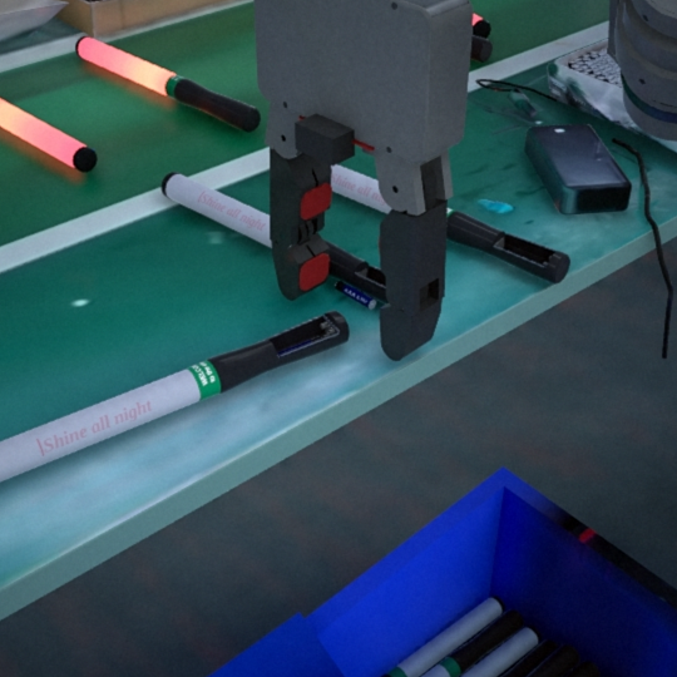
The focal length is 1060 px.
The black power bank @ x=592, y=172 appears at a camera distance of 109.4 centimeters.
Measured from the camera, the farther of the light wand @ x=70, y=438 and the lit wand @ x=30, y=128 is the lit wand.
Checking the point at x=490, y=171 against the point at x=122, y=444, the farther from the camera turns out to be the point at x=490, y=171.
